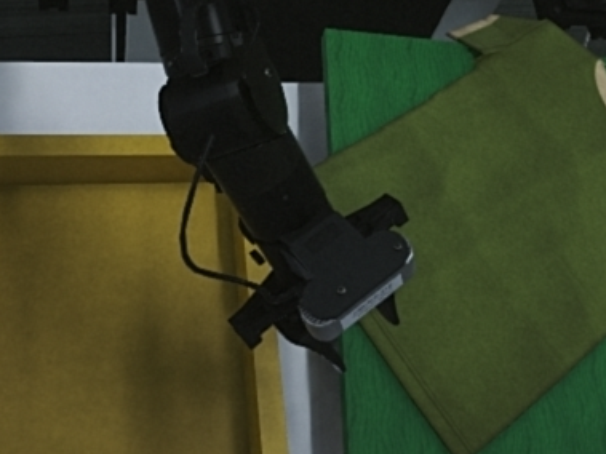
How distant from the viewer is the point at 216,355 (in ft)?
2.73

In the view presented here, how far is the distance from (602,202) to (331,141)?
29.4cm

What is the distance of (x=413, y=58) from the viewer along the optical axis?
3.031 feet

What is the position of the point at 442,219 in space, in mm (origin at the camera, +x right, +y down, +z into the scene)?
(138, -7, 846)

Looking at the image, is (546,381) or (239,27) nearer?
(239,27)

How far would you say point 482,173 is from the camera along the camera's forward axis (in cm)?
87.6

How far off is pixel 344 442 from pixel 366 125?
1.019ft

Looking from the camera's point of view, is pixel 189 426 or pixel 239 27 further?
pixel 189 426

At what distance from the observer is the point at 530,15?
6.812 feet

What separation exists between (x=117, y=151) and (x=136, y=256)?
10.3cm

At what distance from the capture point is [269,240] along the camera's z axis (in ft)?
1.87

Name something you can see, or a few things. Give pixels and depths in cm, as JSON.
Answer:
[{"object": "board", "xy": [587, 422], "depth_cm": 79.5}, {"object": "shirt", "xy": [528, 256], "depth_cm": 84.7}]

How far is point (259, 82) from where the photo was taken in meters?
0.51

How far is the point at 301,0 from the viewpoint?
1148 millimetres

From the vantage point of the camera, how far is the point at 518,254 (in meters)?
0.85

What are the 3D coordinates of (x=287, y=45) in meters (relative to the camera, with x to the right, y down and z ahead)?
(-0.021, -0.261, 1.241)

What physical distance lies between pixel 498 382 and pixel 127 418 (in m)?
0.33
